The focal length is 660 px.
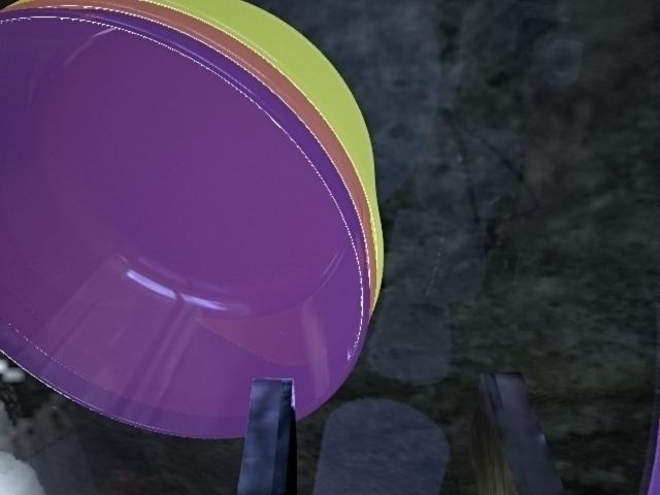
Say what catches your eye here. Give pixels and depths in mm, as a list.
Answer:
- yellow bowl (326,89): 150 mm

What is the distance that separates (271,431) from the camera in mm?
105

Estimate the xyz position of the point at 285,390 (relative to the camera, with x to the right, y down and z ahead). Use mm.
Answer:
(-8, 24, 112)

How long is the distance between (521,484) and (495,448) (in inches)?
0.41

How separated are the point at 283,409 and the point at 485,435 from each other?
0.117 ft

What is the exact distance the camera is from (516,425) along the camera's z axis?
10.6 centimetres

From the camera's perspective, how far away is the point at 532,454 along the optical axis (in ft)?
0.332

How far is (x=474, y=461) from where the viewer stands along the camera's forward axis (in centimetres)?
12.2

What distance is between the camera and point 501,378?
0.114m

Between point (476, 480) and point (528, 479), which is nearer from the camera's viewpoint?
point (528, 479)

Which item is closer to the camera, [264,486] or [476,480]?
[264,486]

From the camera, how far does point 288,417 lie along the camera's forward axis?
10.7 cm

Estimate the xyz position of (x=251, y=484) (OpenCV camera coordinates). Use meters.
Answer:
(-0.012, 0.035, 0.097)

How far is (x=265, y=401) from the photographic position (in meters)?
0.110

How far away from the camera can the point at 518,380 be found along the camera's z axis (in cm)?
11.4
